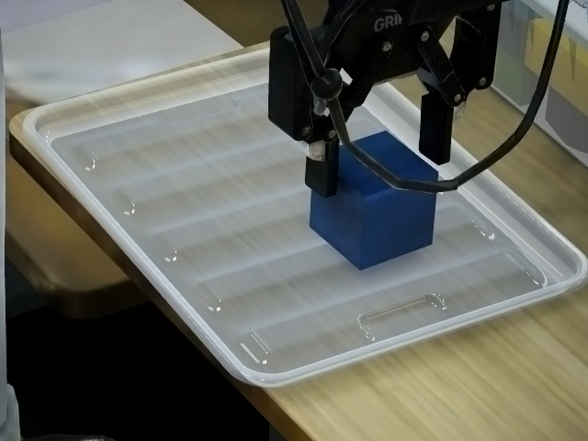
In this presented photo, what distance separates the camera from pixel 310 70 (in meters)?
1.033

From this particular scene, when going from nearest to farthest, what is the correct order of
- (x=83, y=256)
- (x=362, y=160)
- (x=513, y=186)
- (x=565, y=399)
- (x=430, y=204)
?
(x=362, y=160) → (x=565, y=399) → (x=430, y=204) → (x=513, y=186) → (x=83, y=256)

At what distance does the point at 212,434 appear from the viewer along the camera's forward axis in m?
2.593

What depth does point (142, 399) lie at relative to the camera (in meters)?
2.639

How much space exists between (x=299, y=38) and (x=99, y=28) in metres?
0.874

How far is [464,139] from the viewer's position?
1.451 metres

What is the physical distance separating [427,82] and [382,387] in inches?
7.45

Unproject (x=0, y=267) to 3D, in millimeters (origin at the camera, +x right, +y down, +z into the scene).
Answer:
(-119, 19, 929)

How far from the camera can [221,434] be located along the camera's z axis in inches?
102.11

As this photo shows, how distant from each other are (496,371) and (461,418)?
4.7cm

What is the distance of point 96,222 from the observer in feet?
4.469

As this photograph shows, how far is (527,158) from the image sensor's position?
143.5 cm

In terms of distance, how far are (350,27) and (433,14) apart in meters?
0.096

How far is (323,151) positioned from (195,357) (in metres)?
1.441

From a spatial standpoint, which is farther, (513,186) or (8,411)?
(513,186)

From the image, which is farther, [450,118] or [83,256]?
[83,256]

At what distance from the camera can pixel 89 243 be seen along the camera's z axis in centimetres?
163.0

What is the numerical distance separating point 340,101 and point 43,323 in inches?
60.14

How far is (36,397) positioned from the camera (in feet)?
8.643

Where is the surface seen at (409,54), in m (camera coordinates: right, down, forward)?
(0.064, -0.093, 1.285)

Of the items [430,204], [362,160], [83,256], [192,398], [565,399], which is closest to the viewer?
[362,160]

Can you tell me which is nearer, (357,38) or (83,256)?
(357,38)

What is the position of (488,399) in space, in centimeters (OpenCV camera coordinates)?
(10.4, 9.6, 123.5)
